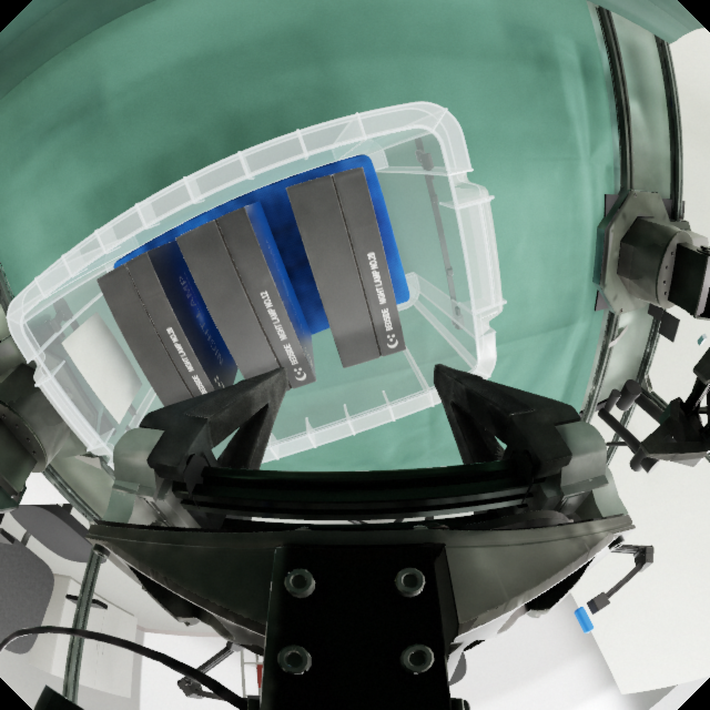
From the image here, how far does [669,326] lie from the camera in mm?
408

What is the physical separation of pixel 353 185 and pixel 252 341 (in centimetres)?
12.9

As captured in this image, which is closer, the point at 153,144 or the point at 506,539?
the point at 506,539

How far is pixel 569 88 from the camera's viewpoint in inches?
9.86

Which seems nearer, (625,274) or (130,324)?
(130,324)

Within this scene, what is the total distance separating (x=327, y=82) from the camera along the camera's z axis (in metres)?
0.235

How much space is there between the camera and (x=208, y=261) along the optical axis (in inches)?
7.81

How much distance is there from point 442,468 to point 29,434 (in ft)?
1.448

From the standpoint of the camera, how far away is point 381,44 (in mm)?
219

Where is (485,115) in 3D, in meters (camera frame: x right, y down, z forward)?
(0.139, -0.255, 0.268)

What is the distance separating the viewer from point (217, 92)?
0.220 meters

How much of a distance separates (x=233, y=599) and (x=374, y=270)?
21.0 centimetres

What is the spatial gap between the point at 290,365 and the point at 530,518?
20.4 centimetres

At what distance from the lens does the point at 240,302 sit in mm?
216

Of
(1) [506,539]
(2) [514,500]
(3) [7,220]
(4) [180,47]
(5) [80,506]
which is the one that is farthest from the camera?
(5) [80,506]

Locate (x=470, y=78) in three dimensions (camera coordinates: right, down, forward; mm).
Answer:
(121, -289, 245)

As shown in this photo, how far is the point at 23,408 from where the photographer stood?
24.2 cm

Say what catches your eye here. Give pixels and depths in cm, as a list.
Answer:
- grey box (344, 323): 24.0 cm
